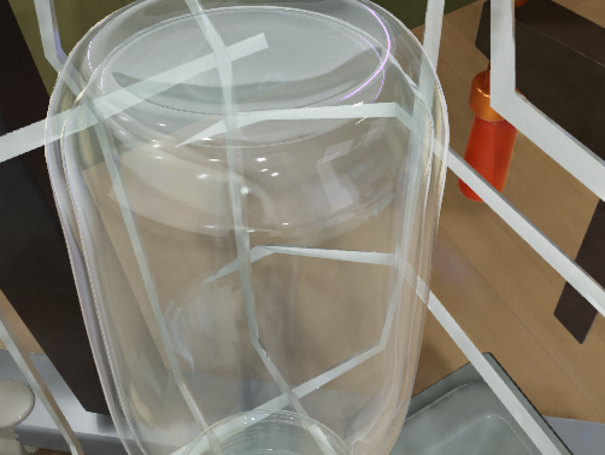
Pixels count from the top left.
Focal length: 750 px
### Which direction and how far sideways to align the fingertips with pixel [592, 263]? A rough figure will do. Reply in plain English.
13 centimeters to the right, more or less.

### How far does the hand need to go straight ahead to be even with pixel [592, 263]? A rough figure will do. Reply in plain English.
Pixel [592, 263] is 17 centimeters ahead.

